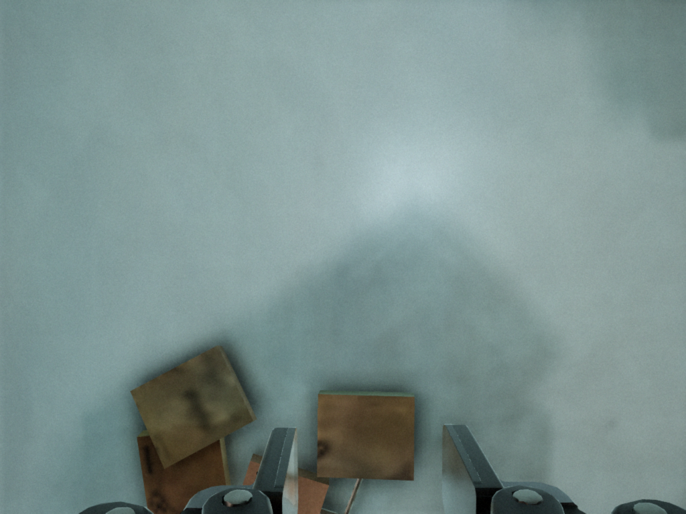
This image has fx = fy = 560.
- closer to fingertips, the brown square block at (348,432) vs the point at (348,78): The brown square block at (348,432).
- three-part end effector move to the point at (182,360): Left by 5.5 centimetres, up by 1.9 centimetres and forward by 2.8 centimetres.
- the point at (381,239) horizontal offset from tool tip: Right by 0.5 centimetres.
